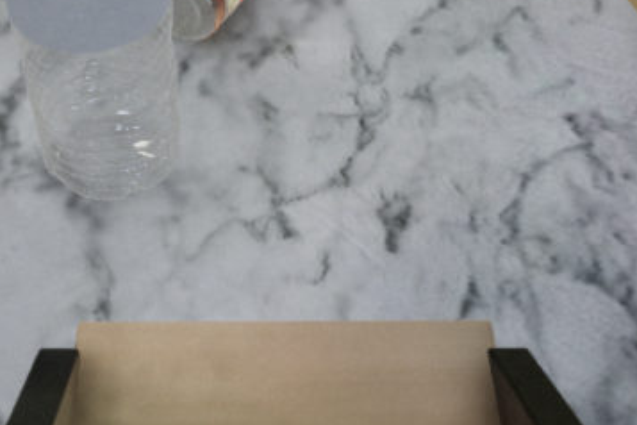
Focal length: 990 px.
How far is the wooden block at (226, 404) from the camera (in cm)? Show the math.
True size: about 7.2 cm
Edge pixels: (75, 405), (497, 403)
Size in pixels = sqrt((497 - 75)^2 + (405 - 403)^2) = 422 px
Depth = focal length * true size / size in pixels = 990 * 7.2 / 422 = 16.9 cm
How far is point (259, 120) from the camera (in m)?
0.468
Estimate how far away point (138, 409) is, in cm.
16.7
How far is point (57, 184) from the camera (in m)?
0.444
